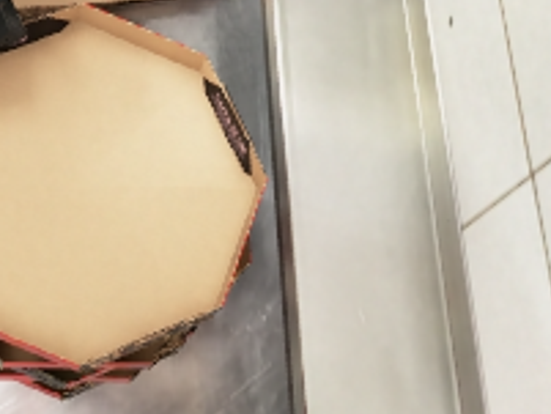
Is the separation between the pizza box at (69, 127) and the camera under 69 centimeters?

no

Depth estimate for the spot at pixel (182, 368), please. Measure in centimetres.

115.0

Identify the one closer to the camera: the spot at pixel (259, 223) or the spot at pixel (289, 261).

spot at pixel (289, 261)

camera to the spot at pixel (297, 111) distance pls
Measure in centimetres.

110.9

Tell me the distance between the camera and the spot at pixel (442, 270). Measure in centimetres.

109.6

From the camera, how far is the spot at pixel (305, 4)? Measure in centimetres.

116.1

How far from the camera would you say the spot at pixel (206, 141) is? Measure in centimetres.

105.3

